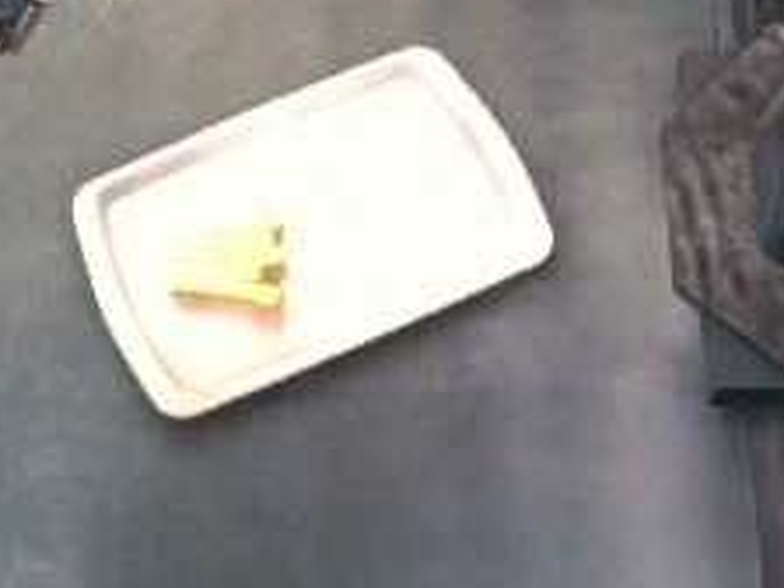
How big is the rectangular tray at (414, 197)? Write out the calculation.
True size ≈ 22.4 cm
Edge pixels: (105, 315), (506, 139)
Apparent size = √((506 − 105)² + (315 − 139)²) = 438 px
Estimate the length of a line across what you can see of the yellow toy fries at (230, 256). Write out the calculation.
True size ≈ 5.9 cm
Edge pixels: (171, 251), (286, 261)
Apparent size = √((286 − 171)² + (261 − 251)²) = 115 px
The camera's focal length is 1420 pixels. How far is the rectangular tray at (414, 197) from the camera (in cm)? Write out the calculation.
Distance from the camera = focal length × true size ÷ apparent size = 1420 × 22.4 ÷ 438 = 72.6 cm
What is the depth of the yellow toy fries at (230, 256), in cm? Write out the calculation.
Distance from the camera = focal length × true size ÷ apparent size = 1420 × 5.9 ÷ 115 = 72.9 cm
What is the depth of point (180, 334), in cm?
71.0
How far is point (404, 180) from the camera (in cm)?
73.5
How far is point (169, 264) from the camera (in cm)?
72.9
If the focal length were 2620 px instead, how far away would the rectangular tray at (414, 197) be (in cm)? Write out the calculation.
Distance from the camera = focal length × true size ÷ apparent size = 2620 × 22.4 ÷ 438 = 134.0 cm
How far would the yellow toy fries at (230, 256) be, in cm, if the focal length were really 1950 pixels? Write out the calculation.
Distance from the camera = focal length × true size ÷ apparent size = 1950 × 5.9 ÷ 115 = 100.0 cm
